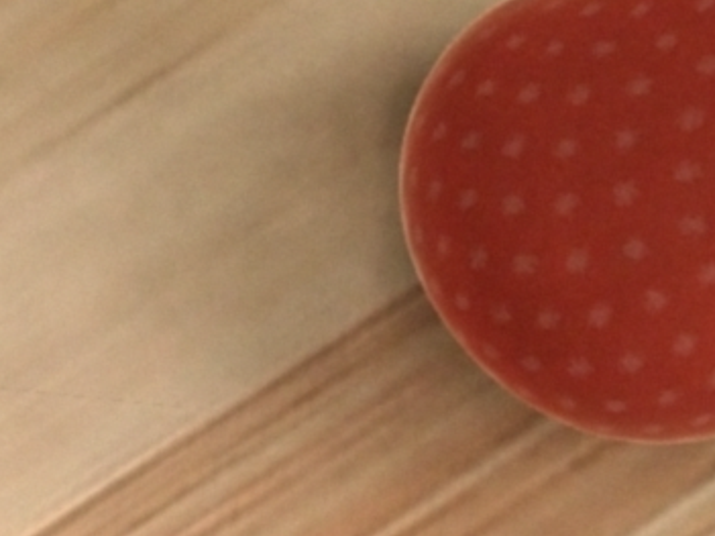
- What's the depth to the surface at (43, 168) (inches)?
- The camera is 6.5 in from the surface at (43, 168).
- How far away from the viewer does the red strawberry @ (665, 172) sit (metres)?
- It's 0.135 m away.
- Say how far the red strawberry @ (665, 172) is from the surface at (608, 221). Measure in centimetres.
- Close to 0.5 cm.
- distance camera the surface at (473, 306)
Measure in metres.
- The depth is 0.143 m.
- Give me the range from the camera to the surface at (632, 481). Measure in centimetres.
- 17.1 cm.
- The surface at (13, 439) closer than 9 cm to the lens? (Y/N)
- N
